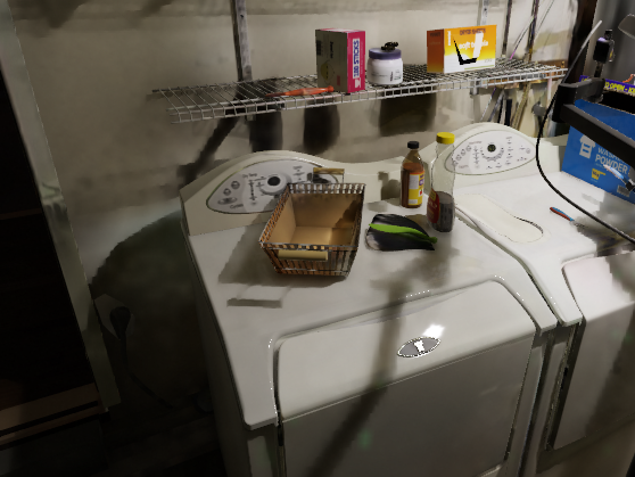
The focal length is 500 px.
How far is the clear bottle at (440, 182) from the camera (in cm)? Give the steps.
Actual size ≈ 22.0 cm
Edges: (440, 143), (440, 232)
Size in pixels = 232 - 143 = 89 px
Depth = focal length · actual size / size in pixels = 500 · 22.0 / 89 = 123.6 cm
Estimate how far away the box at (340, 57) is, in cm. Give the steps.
Actual size ≈ 15.2 cm
Edges: (340, 28), (340, 91)
Size in pixels = 91 - 28 = 63 px
Depth = focal length · actual size / size in pixels = 500 · 15.2 / 63 = 120.6 cm
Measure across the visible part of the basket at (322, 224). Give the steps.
Actual size ≈ 20.4 cm
Edges: (269, 216), (360, 227)
Size in pixels = √((360 - 269)² + (227 - 216)²) = 92 px
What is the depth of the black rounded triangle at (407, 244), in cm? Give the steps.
Actual size ≈ 16.7 cm
Edges: (366, 237), (434, 249)
Size in pixels = √((434 - 366)² + (249 - 237)²) = 69 px
Depth = focal length · actual size / size in pixels = 500 · 16.7 / 69 = 121.0 cm
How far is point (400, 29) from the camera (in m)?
1.642
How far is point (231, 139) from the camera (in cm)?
152.8
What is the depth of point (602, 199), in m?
1.466
